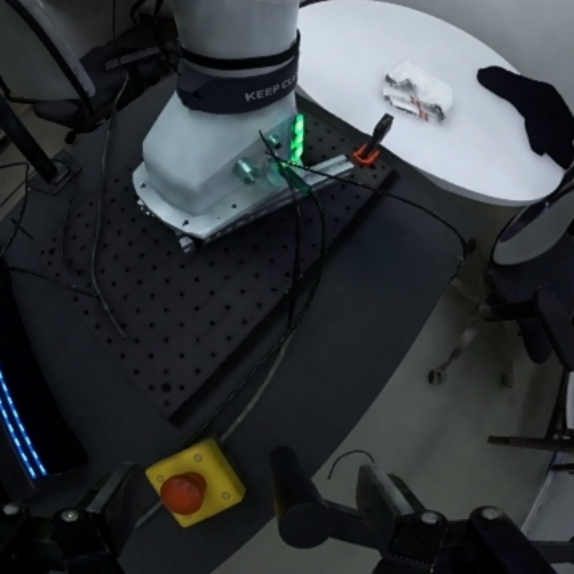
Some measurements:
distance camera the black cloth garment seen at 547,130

It's 23.6 inches away.

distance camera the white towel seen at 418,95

It's 22.8 inches away.

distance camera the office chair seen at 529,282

It's 31.2 inches away.

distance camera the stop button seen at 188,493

It's 8.8 inches away.

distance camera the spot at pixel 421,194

It's 17.6 inches away.

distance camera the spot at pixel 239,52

It's 8.3 inches away.

